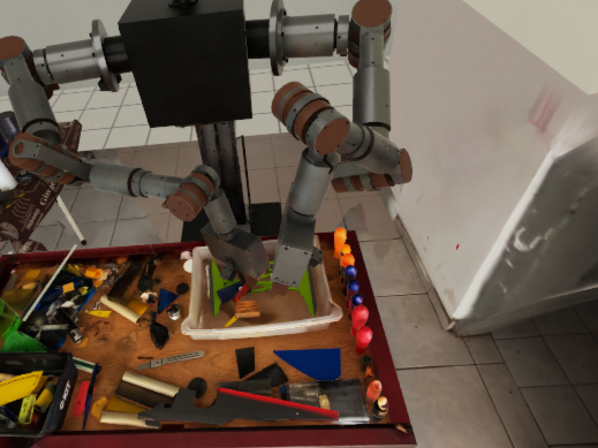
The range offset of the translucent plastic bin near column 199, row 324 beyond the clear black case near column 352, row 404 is 12.2 centimetres.
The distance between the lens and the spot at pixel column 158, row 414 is 73.2 centimetres.
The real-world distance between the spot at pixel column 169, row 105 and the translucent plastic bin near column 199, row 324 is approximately 56.2 centimetres.
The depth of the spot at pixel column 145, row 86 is 89.4 centimetres.
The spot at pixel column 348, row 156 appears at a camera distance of 58.4 centimetres.
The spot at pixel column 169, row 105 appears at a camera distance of 94.1 centimetres.
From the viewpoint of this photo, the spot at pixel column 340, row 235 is 95.7 centimetres away.
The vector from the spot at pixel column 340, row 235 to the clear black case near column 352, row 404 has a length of 37.1 centimetres.
